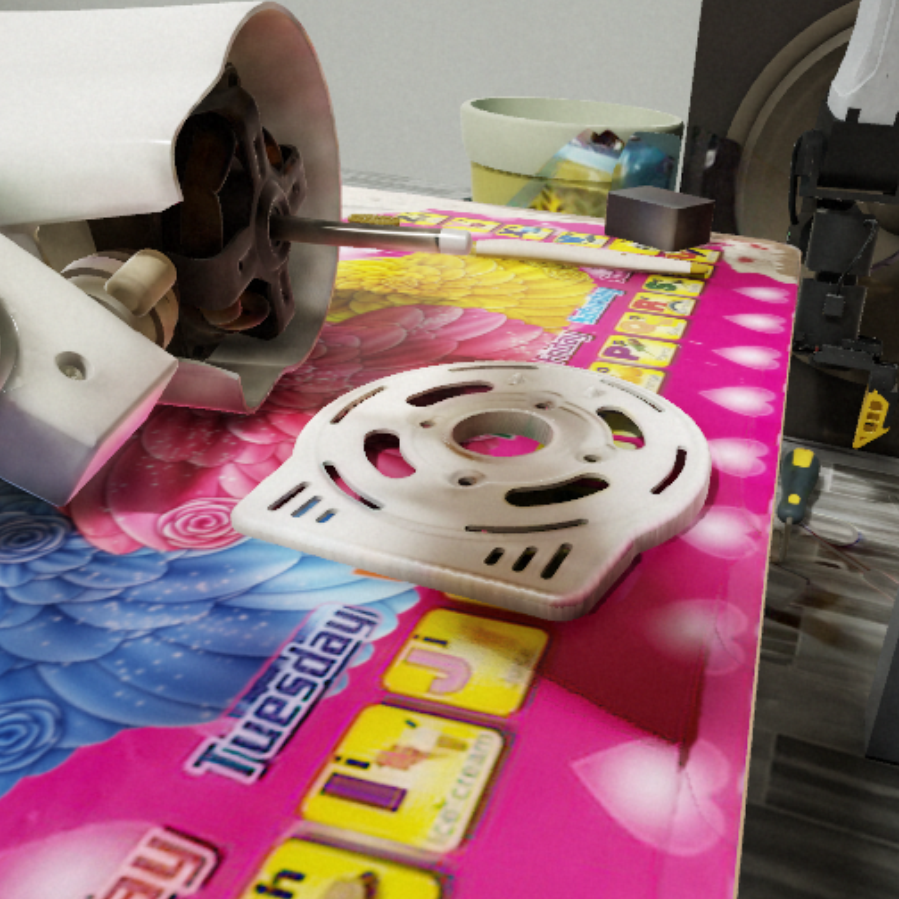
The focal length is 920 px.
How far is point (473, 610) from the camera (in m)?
0.205
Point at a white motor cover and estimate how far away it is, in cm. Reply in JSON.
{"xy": [427, 498], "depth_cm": 23.4}
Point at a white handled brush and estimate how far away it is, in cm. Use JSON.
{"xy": [486, 247], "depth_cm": 46.3}
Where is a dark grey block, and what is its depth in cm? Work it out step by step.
Pixel: (650, 204)
Endpoints: (606, 206), (711, 230)
Size in pixels = √((711 − 606)² + (230 − 206)²) = 108 px
True size ≈ 6.2 cm
Depth = focal length × true size ÷ size in pixels = 920 × 6.2 ÷ 108 = 52.8 cm
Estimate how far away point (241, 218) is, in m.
0.285
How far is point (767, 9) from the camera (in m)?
0.867
